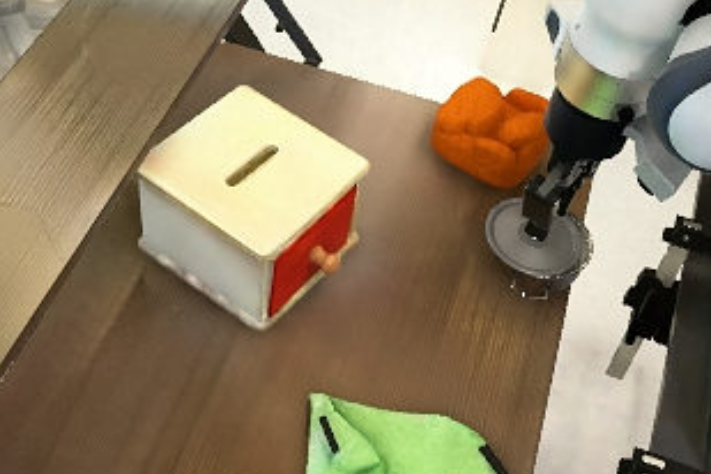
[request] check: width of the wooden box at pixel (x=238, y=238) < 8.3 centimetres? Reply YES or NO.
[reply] NO
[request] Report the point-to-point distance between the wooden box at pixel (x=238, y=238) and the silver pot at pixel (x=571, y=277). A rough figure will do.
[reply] 33 centimetres
